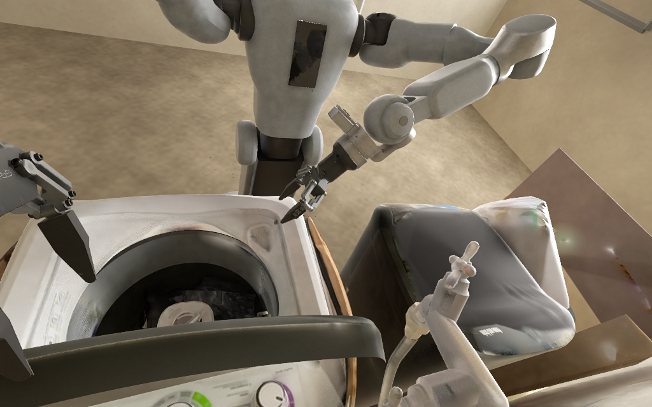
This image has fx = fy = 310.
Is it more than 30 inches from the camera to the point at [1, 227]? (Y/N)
Y.

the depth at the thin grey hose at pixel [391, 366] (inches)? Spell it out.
Seventeen inches.

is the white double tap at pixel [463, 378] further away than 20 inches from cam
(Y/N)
N.

